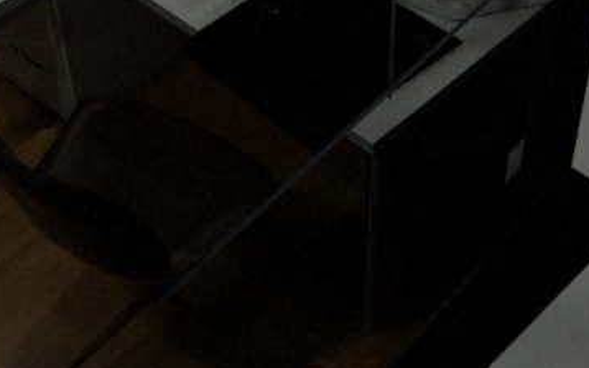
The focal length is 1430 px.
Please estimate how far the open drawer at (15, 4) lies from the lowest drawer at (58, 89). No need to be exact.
around 42 cm
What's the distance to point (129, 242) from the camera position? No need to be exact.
around 292 cm
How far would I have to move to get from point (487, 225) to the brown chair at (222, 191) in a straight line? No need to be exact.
around 68 cm
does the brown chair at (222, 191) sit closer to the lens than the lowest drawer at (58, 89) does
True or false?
true
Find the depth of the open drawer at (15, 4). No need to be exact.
around 355 cm
